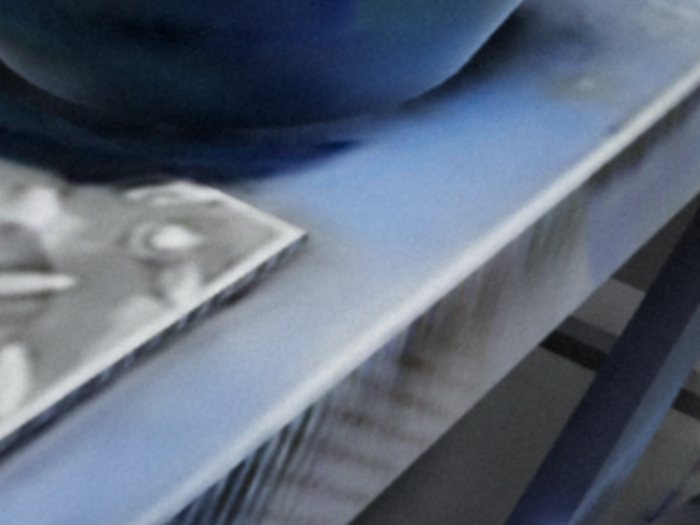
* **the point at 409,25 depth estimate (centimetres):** 31.2
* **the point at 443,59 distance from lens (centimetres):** 34.4
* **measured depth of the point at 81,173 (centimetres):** 31.5
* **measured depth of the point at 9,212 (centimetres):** 30.1
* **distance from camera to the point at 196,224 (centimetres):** 30.0
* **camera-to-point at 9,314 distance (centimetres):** 27.0
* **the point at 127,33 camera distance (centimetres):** 30.3
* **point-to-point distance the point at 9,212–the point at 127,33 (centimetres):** 4.9
